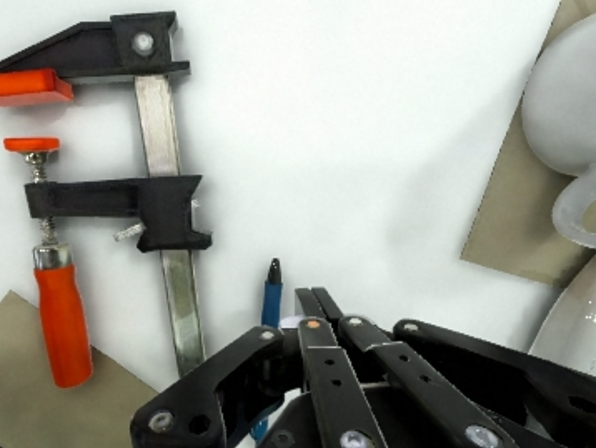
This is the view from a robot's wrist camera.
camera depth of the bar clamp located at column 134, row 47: 154 millimetres
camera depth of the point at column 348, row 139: 203 millimetres
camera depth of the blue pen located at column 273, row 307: 199 millimetres
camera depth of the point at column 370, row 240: 217 millimetres
